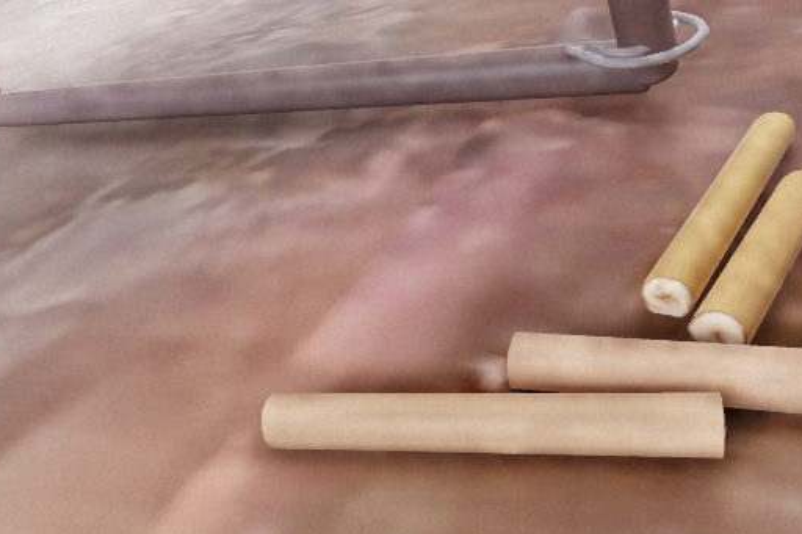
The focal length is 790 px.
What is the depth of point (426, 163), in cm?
26.1
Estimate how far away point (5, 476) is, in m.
0.17
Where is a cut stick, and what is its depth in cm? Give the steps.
Pixel: (771, 260)
Opposite edges: (737, 246), (785, 276)
Apparent size = √((785 − 737)² + (276 − 246)²) = 57 px
True size ≈ 1.1 cm
Distance = focal length × true size / apparent size = 790 × 1.1 / 57 = 15.2 cm
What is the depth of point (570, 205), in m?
0.22
